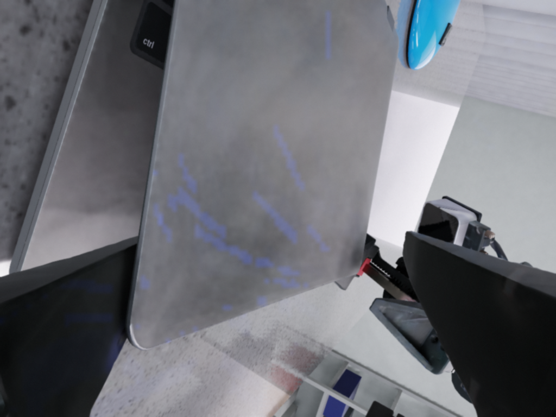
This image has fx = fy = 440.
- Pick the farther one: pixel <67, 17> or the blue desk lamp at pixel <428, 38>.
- It would be the blue desk lamp at pixel <428, 38>.
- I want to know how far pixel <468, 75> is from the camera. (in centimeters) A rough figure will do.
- I'd say 101 centimeters.
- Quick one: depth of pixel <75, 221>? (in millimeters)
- I'd say 153 millimeters.
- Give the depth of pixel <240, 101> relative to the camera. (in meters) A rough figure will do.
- Its depth is about 0.16 meters.
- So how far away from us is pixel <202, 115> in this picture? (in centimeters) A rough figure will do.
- The camera is 14 centimeters from pixel <202, 115>.
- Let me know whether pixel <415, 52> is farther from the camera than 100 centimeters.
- no
